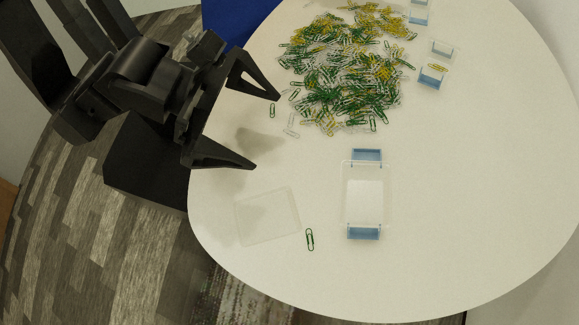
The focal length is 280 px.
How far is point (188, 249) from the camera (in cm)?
92.3
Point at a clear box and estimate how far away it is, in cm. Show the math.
Location: (373, 211)
Opposite edges: (363, 239), (367, 148)
Size in pixels = sqrt((367 - 363)^2 + (239 - 148)^2) = 91 px
Physical size: about 11.2 cm
Distance from the camera = focal length * physical size / size in pixels = 280 * 11.2 / 91 = 34.5 cm
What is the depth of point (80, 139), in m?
0.35
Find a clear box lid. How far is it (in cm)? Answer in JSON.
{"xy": [272, 208], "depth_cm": 34.6}
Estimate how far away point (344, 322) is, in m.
0.78
